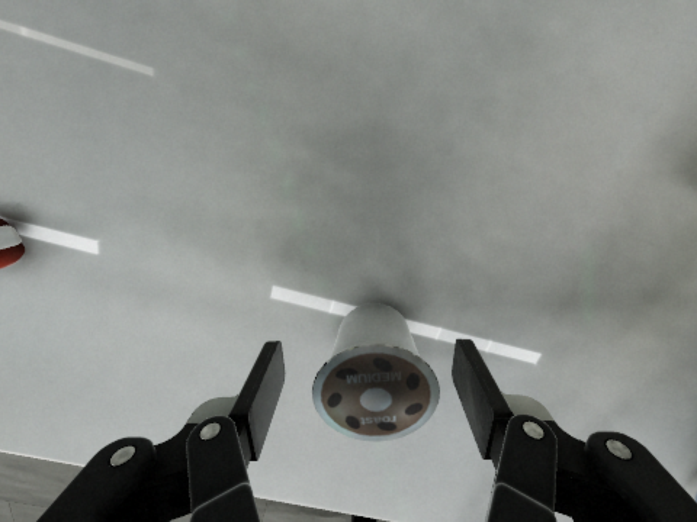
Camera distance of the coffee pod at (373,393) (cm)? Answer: 11.5 centimeters or so.
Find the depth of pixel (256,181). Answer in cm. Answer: Somewhere near 13.2 centimeters.
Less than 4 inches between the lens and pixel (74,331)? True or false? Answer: false
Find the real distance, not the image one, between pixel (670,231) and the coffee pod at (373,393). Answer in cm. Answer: Approximately 15.5 centimeters.
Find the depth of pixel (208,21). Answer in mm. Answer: Roughly 111 millimeters from the viewpoint.
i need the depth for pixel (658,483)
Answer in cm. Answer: 6.1 centimeters from the camera.
